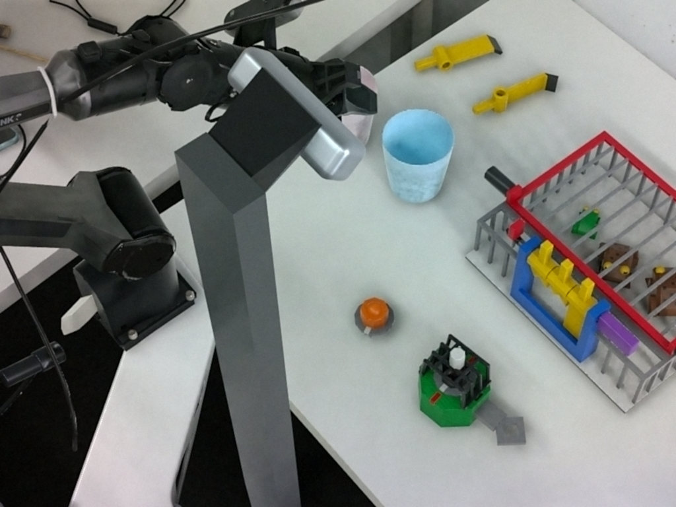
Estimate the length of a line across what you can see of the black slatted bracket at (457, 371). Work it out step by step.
Actual size ~ 6.3 cm
Edge pixels: (432, 351), (482, 391)
Size in the image = sqrt((482 - 432)**2 + (391 - 351)**2) = 64 px
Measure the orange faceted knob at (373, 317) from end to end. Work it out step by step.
Actual size ~ 4.1 cm
Edge pixels: (359, 329), (389, 305)
Size in the image = sqrt((389 - 359)**2 + (329 - 305)**2) = 38 px
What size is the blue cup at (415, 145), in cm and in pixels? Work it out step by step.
Actual size ~ 10.0 cm
Edge pixels: (401, 199), (425, 109)
Size in the image = sqrt((425 - 401)**2 + (199 - 109)**2) = 93 px
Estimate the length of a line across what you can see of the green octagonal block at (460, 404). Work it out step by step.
Actual size ~ 10.5 cm
Edge pixels: (418, 391), (524, 424)
Size in the image = sqrt((524 - 418)**2 + (424 - 391)**2) = 111 px
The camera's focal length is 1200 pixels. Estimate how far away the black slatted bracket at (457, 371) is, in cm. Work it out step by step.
Distance from the camera = focal length * actual size / size in the image = 1200 * 6.3 / 64 = 118.1 cm
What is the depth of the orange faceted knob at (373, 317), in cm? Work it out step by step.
Distance from the camera = focal length * actual size / size in the image = 1200 * 4.1 / 38 = 129.5 cm
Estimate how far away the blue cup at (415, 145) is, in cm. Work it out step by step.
Distance from the camera = focal length * actual size / size in the image = 1200 * 10.0 / 93 = 129.0 cm
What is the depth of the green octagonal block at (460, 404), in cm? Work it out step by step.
Distance from the camera = focal length * actual size / size in the image = 1200 * 10.5 / 111 = 113.5 cm
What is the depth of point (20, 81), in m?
0.923
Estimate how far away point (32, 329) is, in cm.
209.9
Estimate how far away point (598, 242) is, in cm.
126.9
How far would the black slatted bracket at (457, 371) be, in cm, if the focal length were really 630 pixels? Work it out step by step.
Distance from the camera = focal length * actual size / size in the image = 630 * 6.3 / 64 = 62.0 cm
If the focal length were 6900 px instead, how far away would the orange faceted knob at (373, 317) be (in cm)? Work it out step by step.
Distance from the camera = focal length * actual size / size in the image = 6900 * 4.1 / 38 = 744.5 cm
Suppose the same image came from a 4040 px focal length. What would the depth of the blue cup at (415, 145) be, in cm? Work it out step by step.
Distance from the camera = focal length * actual size / size in the image = 4040 * 10.0 / 93 = 434.4 cm
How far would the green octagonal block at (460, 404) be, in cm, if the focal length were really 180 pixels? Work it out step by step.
Distance from the camera = focal length * actual size / size in the image = 180 * 10.5 / 111 = 17.0 cm
